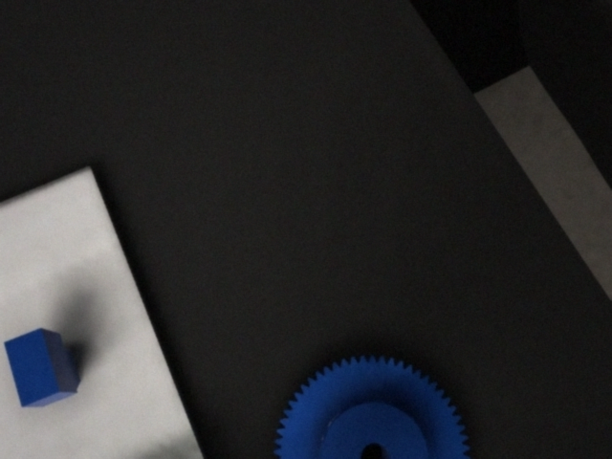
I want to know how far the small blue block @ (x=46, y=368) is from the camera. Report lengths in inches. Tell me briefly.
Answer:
The distance from the camera to the small blue block @ (x=46, y=368) is 7.4in.
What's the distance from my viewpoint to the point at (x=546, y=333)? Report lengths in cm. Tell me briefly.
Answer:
The point at (x=546, y=333) is at a depth of 22.3cm.
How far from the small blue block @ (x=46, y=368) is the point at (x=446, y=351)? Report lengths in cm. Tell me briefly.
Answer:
Between the point at (x=446, y=351) and the small blue block @ (x=46, y=368), the distance is 13.0cm.
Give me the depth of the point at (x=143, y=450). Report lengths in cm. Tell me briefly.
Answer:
The estimated depth of the point at (x=143, y=450) from the camera is 20.7cm.
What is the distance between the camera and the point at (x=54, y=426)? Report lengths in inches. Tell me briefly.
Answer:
The point at (x=54, y=426) has a depth from the camera of 8.2in.
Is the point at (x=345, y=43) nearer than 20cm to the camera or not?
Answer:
no
